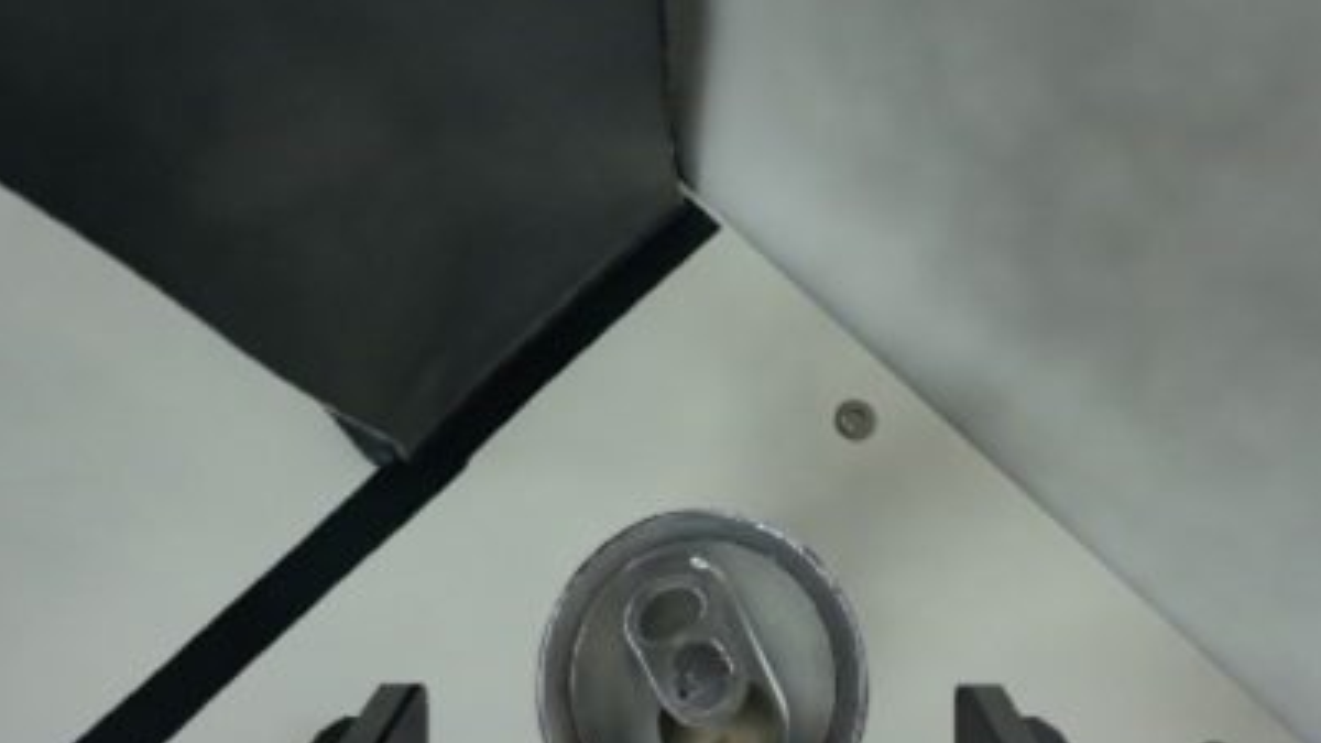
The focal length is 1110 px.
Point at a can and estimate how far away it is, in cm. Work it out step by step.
Location: (705, 681)
Opposite edges: (538, 658), (867, 658)
Span in pixels = 867 - 538 = 329 px
Actual span ≈ 5.4 cm
Distance from the camera = focal length · actual span / span in pixels = 1110 · 5.4 / 329 = 18.2 cm
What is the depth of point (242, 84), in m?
0.202
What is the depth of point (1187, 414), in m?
0.238
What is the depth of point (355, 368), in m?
0.289
